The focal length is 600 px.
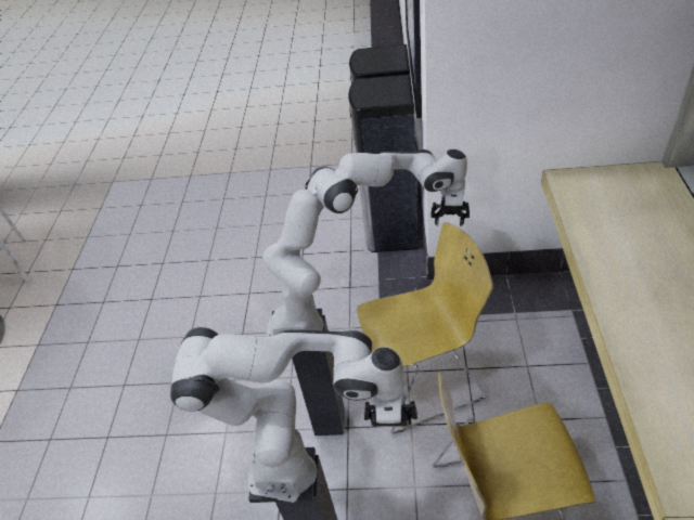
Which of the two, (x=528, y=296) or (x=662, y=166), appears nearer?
(x=662, y=166)

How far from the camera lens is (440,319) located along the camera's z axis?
2727mm

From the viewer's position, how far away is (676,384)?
6.711ft

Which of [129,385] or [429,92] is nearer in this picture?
[429,92]

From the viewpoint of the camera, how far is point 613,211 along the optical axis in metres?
2.659

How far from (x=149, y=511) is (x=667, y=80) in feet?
9.673

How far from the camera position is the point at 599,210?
2.673 metres

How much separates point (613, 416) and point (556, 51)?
1.652m

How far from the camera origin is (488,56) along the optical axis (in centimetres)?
249.5

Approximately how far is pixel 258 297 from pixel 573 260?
5.885ft

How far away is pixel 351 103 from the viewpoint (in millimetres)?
3005

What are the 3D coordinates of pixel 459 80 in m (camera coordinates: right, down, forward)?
(0.482, -0.770, 2.575)

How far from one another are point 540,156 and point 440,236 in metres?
0.660

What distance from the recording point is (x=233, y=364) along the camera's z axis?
1.422m

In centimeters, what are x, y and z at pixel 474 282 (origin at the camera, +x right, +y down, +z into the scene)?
(53.0, 9.3, 249.7)

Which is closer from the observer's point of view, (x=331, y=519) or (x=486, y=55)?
(x=331, y=519)

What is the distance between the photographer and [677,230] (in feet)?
8.337
